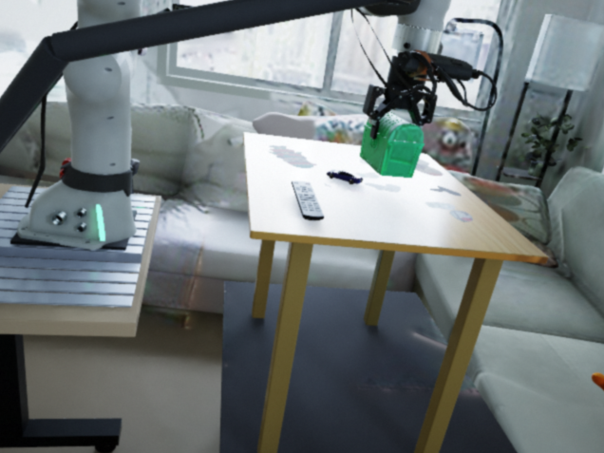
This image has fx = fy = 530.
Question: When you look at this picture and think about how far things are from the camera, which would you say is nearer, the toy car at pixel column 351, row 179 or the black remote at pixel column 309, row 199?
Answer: black remote

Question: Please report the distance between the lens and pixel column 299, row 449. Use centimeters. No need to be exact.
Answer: 111

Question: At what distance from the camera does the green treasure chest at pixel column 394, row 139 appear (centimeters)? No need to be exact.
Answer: 102

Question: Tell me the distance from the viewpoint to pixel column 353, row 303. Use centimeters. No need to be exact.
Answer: 168

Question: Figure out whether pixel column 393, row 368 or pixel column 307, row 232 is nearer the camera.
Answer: pixel column 307, row 232

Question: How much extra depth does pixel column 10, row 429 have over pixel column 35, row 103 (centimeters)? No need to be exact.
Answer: 95

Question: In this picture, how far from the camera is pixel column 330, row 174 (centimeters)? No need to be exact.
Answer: 112

